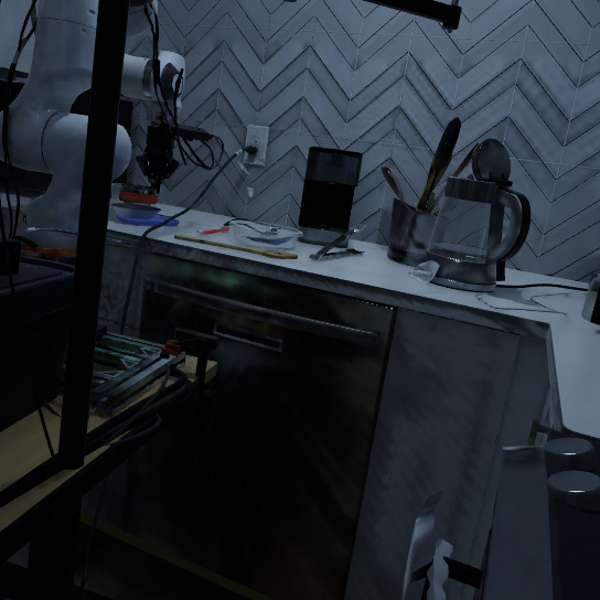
[request] What does the glass vessel at column 472, row 202 measure lengthwise in m? Answer in a sentence.
[reply] The object referred to as the glass vessel at column 472, row 202 is roughly 0.30 metres long.
[request] How far from the glass vessel at column 472, row 202 is the black silver coffee maker at column 320, row 196 in m? Answer in a sentence.
[reply] The direct distance between the black silver coffee maker at column 320, row 196 and the glass vessel at column 472, row 202 works out to 0.55 metres.
[request] Looking at the glass vessel at column 472, row 202, how wide is it in m? Answer in a sentence.
[reply] In reality, the glass vessel at column 472, row 202 is 0.19 metres wide.
[request] Which is the more distant of the black silver coffee maker at column 320, row 196 and the glass vessel at column 472, row 202? Answer in a sentence.
[reply] Comparing the glass vessel at column 472, row 202 and the black silver coffee maker at column 320, row 196, the more distant object is the black silver coffee maker.
